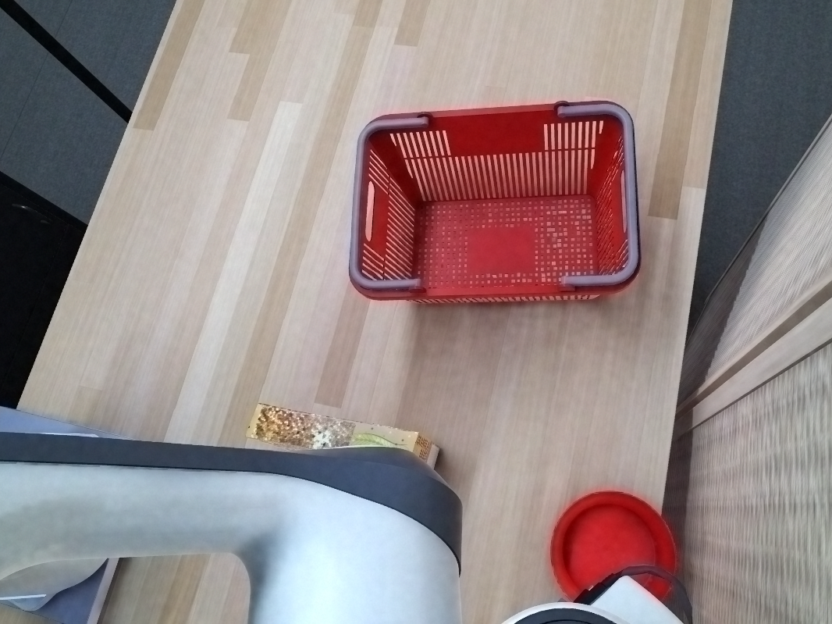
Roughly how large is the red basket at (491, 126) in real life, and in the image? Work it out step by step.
Physical size ≈ 27.7 cm
Edges: (352, 205), (638, 198)
Size in pixels = √((638 - 352)² + (205 - 198)²) = 286 px
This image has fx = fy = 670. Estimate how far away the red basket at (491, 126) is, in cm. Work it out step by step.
Depth = focal length × physical size / size in pixels = 670 × 27.7 / 286 = 64.9 cm
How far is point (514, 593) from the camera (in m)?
0.682
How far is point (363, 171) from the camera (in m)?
0.681
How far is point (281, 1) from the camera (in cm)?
94.4
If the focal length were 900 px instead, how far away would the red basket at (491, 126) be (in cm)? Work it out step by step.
Depth = focal length × physical size / size in pixels = 900 × 27.7 / 286 = 87.2 cm
